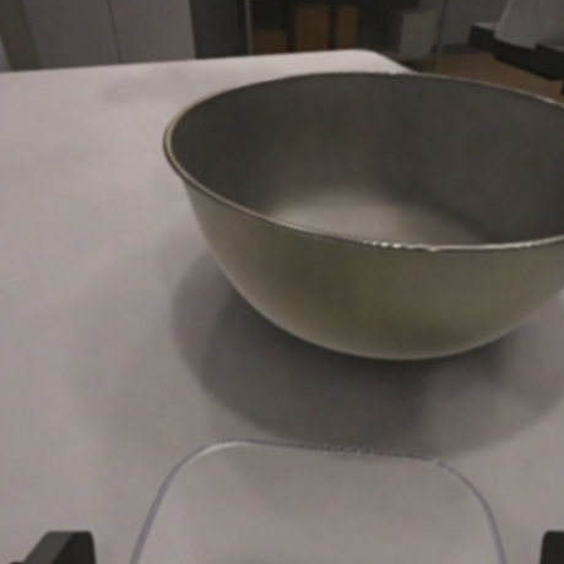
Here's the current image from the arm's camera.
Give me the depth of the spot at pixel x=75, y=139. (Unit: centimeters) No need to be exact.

49 cm

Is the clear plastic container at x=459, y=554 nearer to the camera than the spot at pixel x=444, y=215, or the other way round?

the clear plastic container at x=459, y=554

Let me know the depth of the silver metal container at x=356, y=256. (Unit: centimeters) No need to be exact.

16 cm

